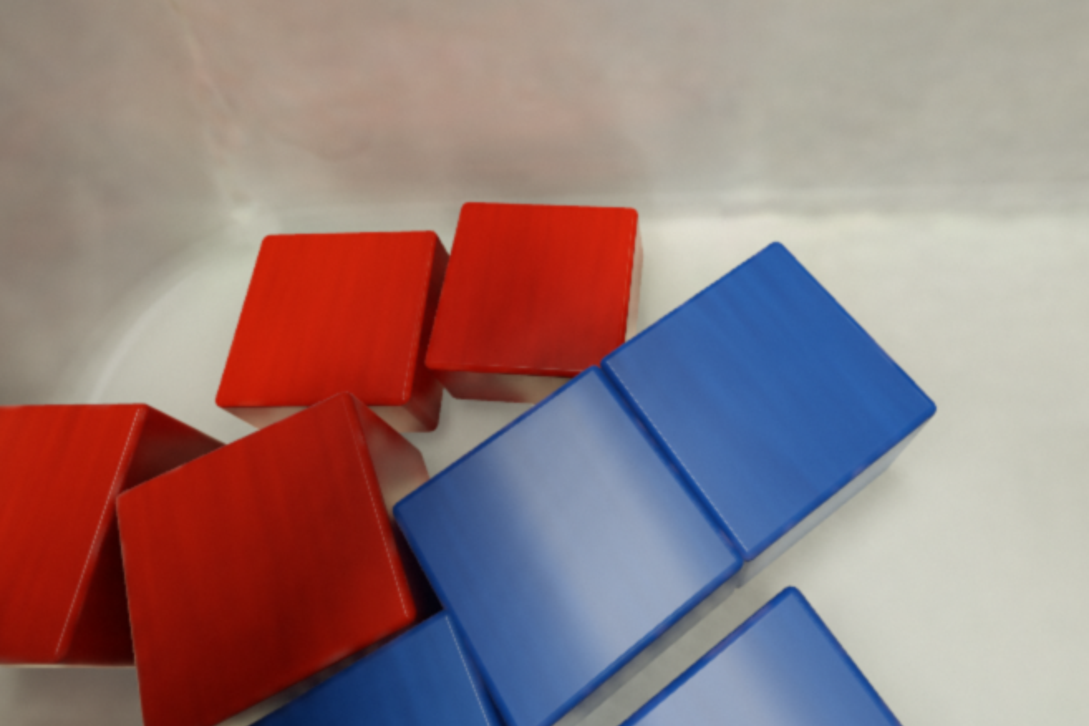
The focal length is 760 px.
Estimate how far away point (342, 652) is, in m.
0.086
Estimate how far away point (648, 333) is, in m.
0.103
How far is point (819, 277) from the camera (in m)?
0.140
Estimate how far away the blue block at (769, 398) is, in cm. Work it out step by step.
Physical span ≈ 3.4 cm
Edge pixels: (697, 293), (842, 505)
Span in pixels = sqrt((842 - 697)^2 + (505 - 293)^2) = 257 px
Distance = focal length * physical span / span in pixels = 760 * 3.4 / 257 = 10.1 cm
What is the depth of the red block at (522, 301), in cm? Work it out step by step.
Physical span ≈ 3.3 cm
Edge pixels: (439, 296), (638, 309)
Span in pixels = sqrt((638 - 439)^2 + (309 - 296)^2) = 199 px
Distance = focal length * physical span / span in pixels = 760 * 3.3 / 199 = 12.6 cm
